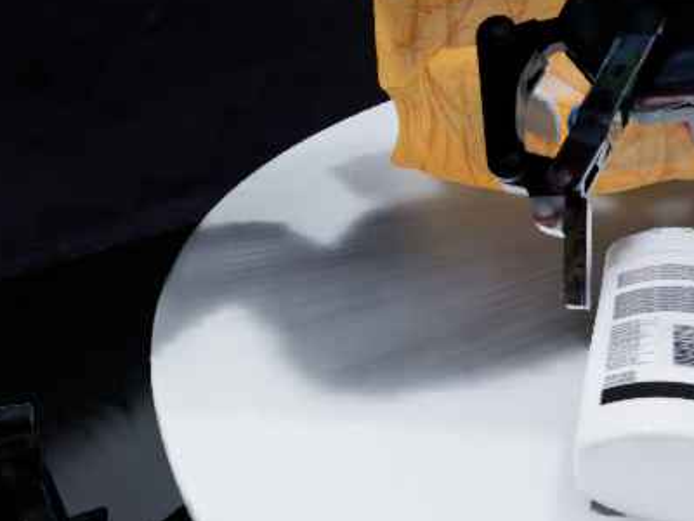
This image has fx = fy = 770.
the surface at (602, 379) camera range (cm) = 20.8
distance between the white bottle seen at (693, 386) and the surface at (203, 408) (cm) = 16.0
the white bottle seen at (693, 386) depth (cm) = 19.4
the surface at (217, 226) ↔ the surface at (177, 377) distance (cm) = 17.3
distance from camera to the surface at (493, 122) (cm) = 27.5
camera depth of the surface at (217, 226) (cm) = 45.7
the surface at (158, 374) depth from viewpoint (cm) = 30.3
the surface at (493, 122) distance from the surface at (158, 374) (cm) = 16.0
